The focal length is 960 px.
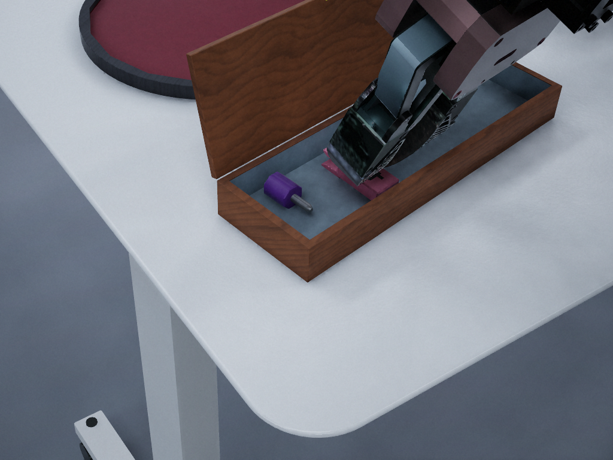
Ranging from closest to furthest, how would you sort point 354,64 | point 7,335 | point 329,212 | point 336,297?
point 336,297, point 329,212, point 354,64, point 7,335

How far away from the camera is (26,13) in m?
0.725

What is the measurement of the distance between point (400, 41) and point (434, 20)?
19 millimetres

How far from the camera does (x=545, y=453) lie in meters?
1.389

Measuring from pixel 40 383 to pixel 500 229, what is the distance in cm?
105.2

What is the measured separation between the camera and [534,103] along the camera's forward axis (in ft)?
2.016

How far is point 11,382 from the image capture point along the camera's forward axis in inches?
57.07

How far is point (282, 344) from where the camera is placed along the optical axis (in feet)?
1.617

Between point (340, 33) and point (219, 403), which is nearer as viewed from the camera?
point (340, 33)

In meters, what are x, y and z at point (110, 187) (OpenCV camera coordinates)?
(-0.119, -0.026, 0.579)

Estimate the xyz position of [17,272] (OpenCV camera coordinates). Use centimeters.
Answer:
(-49.2, 7.2, 162.6)

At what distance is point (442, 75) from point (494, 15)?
37mm

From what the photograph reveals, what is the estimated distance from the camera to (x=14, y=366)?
4.833ft

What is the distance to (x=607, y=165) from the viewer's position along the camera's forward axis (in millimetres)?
614

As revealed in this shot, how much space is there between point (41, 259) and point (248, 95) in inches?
47.09

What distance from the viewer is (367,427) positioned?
1411mm

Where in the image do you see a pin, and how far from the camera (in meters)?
(288, 194), 0.550 meters
